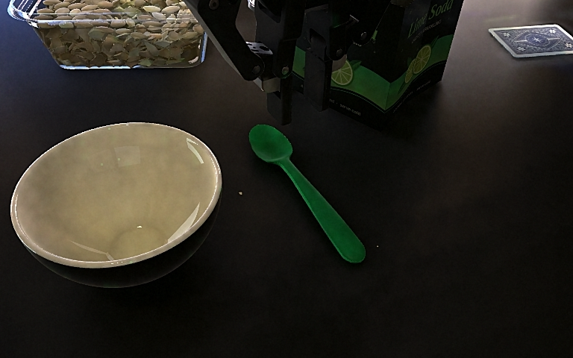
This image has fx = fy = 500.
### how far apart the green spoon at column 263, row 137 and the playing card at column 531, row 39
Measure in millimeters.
344mm

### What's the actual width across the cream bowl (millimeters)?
112mm

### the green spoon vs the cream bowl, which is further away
the green spoon

